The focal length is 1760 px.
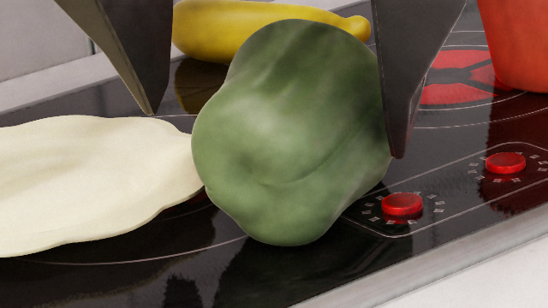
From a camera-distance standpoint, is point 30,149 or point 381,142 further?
point 30,149

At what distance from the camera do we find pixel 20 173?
507 millimetres

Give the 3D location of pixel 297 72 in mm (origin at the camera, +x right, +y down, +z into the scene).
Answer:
(6, -21, 446)

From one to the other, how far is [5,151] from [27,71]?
0.10 metres

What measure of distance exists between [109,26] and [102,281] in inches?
2.52

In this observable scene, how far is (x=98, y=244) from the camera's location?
458mm

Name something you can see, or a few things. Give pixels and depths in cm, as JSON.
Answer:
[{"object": "green bell pepper", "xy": [252, 150], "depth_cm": 43.1}]

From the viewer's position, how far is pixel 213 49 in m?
0.57

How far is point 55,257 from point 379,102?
0.09 metres

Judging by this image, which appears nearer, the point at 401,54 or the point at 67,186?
the point at 401,54

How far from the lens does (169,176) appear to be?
0.47 meters

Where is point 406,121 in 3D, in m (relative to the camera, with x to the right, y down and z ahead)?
(0.033, -0.008, 0.435)

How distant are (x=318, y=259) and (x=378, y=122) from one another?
0.142 feet

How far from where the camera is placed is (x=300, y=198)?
17.11 inches

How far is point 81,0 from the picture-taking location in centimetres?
43.5

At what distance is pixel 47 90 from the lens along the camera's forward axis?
0.59 metres

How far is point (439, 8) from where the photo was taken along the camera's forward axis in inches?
15.36

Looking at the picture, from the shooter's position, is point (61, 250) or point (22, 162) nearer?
point (61, 250)
